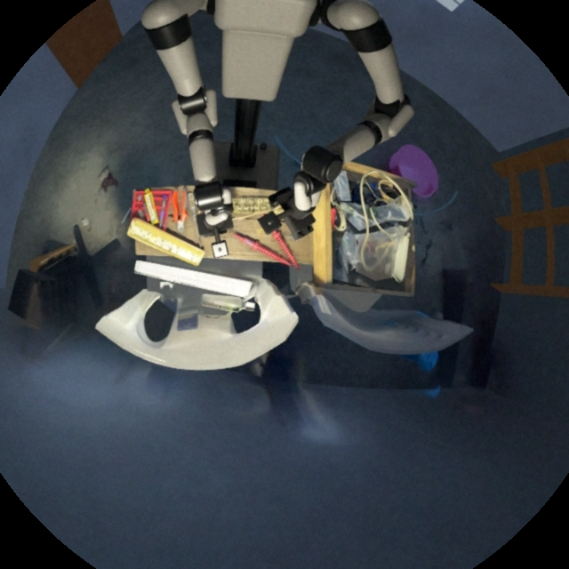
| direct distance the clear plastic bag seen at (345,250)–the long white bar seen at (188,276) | 54.3 cm. |
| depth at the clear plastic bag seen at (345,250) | 74.2 cm. |
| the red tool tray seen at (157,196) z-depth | 70.6 cm. |
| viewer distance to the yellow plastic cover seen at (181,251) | 73.6 cm. |
